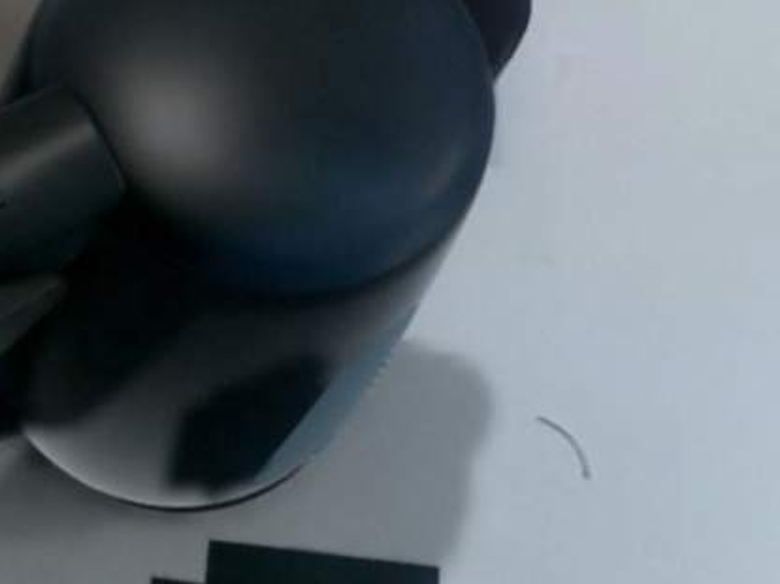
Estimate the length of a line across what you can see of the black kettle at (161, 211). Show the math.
True span ~ 14.1 cm
Endpoints: (13, 52), (350, 414)
Span in the image = sqrt((350 - 13)**2 + (414 - 52)**2) = 495 px
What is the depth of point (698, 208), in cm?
48.5
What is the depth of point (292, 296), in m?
0.200
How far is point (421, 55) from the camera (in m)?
0.212
